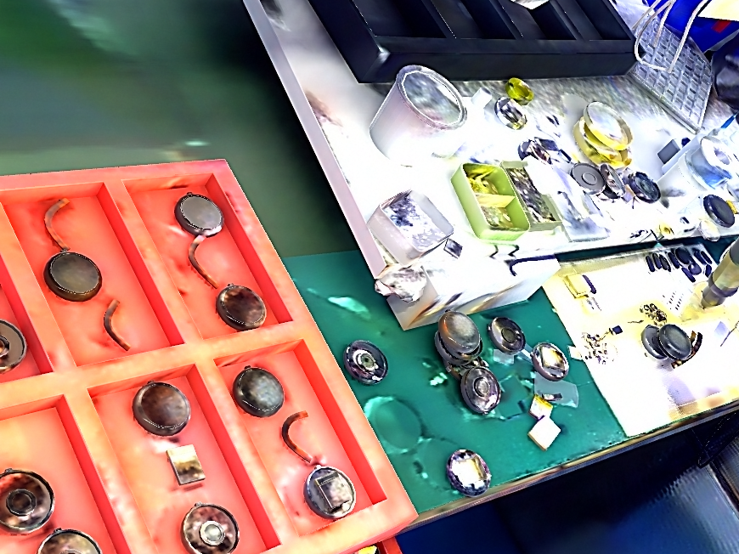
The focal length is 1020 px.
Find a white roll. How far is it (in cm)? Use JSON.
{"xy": [709, 169], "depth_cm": 120.9}
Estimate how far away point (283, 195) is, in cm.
101.2
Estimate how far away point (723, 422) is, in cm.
157.9
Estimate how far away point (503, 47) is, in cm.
116.4
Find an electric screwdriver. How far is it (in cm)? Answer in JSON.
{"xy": [738, 260], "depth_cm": 118.9}
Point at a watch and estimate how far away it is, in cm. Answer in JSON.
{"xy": [467, 468], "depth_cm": 93.2}
